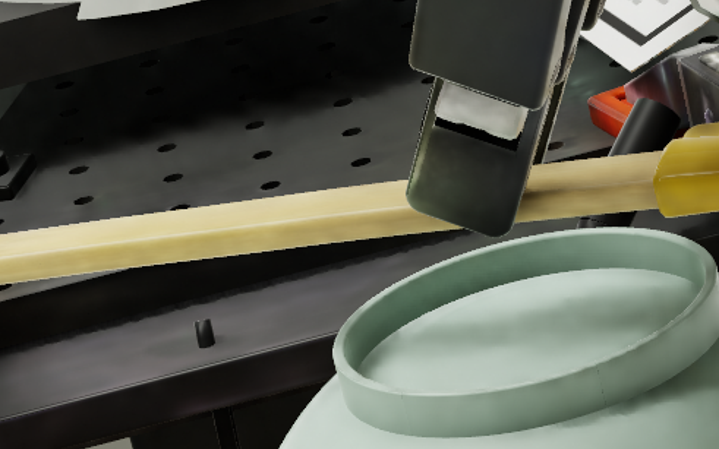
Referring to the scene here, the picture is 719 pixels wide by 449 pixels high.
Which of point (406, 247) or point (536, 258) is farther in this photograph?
point (406, 247)

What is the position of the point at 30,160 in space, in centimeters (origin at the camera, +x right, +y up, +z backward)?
(-9.2, 1.8, -157.5)

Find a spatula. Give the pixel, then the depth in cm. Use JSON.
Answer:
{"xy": [344, 206], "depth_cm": 111.5}

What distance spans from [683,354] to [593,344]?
0.067 feet

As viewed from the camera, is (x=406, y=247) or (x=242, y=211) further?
(x=406, y=247)

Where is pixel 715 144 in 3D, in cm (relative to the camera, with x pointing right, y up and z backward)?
(6.9, 1.6, -109.3)

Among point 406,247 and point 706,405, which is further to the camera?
point 406,247

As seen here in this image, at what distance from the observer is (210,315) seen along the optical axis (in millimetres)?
1483

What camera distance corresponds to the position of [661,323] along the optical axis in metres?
1.11

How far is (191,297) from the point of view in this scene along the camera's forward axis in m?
1.49

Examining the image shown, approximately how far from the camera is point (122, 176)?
5.109 feet

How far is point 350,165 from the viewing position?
152.4 centimetres

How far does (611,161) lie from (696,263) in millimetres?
34

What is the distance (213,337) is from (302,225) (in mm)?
351

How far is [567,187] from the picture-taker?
1097 mm

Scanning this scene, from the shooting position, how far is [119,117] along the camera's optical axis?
160.3cm

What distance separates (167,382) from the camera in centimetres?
145.0
